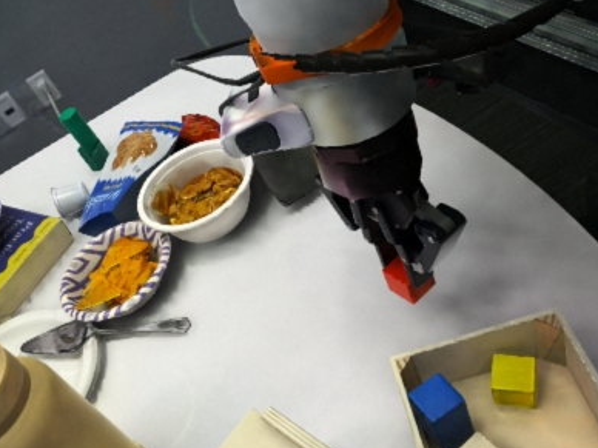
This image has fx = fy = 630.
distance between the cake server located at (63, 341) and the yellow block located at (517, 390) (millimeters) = 487
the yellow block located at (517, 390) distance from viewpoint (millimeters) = 492
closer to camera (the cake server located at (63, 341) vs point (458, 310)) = point (458, 310)
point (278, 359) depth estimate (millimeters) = 617
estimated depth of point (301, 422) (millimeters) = 564
